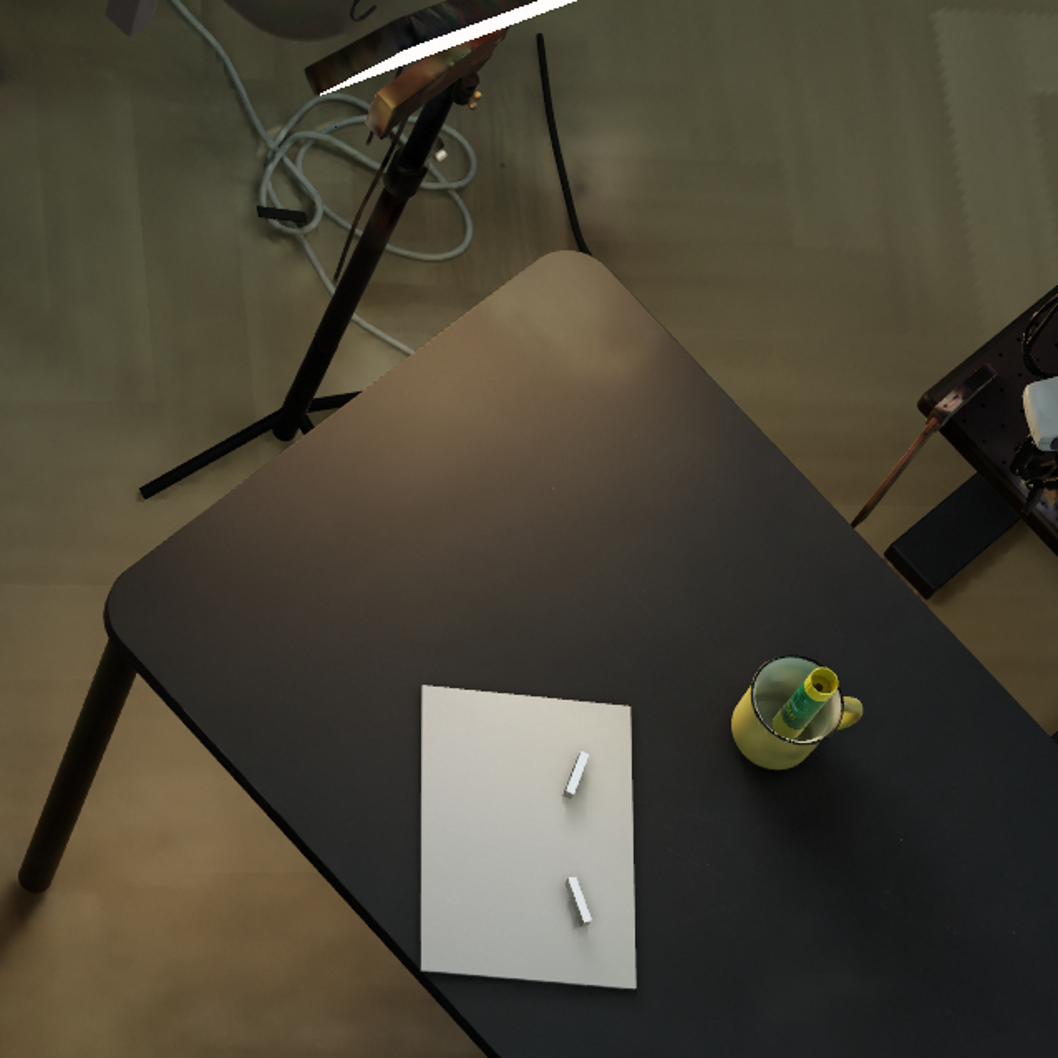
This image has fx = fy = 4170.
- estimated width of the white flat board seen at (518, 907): 0.21 m
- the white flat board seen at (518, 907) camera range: 4.03 m
